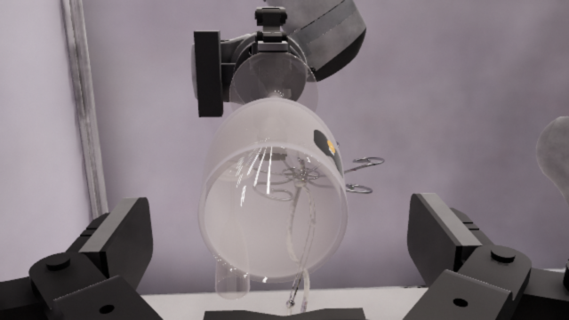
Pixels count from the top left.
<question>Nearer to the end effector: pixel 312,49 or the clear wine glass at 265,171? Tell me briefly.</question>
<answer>The clear wine glass at 265,171 is the nearer one.</answer>
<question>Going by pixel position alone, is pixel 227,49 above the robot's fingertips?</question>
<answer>Yes.</answer>
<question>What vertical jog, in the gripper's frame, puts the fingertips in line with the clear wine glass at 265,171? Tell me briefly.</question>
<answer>Go 0.6 inches down.</answer>
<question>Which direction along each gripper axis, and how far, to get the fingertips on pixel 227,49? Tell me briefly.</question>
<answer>You'd move 2.1 inches left, 1.1 inches up and 14.4 inches forward.</answer>
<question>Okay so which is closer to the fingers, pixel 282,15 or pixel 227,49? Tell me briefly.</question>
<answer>Looks like pixel 282,15.</answer>
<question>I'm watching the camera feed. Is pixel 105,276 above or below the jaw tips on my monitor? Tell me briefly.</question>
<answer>Pixel 105,276 appears below the jaw tips in the camera image.</answer>
